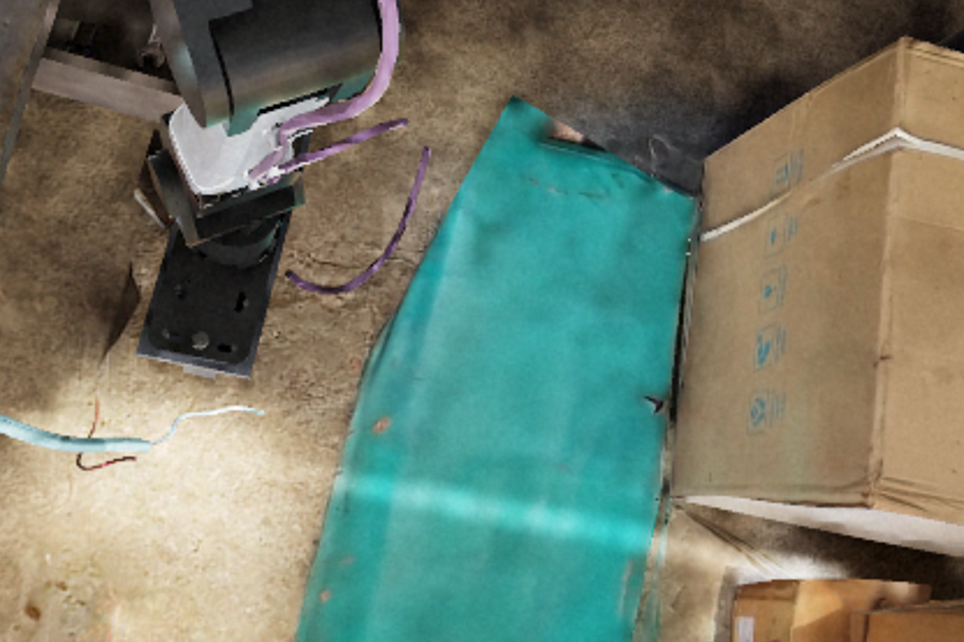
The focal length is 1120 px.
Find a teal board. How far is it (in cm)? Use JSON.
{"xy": [561, 265], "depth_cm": 159.9}
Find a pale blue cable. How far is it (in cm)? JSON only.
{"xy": [75, 443], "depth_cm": 82.0}
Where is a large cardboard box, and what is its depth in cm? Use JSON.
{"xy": [939, 272], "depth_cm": 124.2}
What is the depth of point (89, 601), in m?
1.40
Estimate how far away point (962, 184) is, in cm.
127.3
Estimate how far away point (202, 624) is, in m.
1.43
